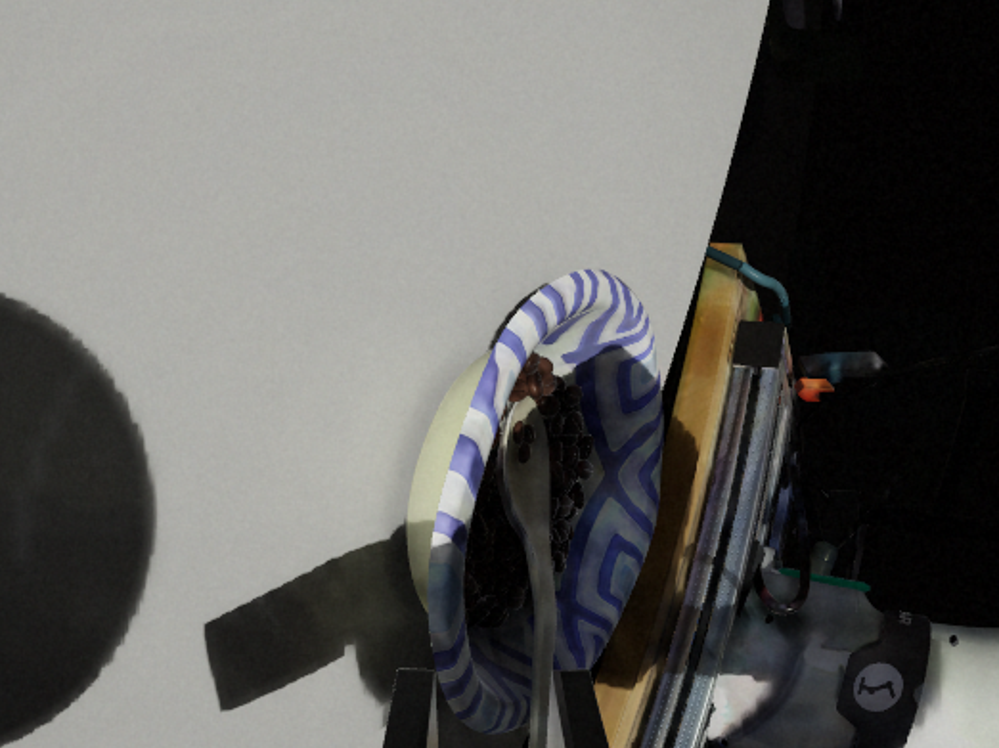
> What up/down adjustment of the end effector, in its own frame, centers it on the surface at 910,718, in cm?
down by 21.5
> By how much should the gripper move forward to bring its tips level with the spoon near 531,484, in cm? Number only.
12.3
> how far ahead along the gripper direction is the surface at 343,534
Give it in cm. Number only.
6.1
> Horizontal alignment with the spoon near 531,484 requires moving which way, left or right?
right
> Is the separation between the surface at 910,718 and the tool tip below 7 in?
No.
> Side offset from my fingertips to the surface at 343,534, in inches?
left by 1.5
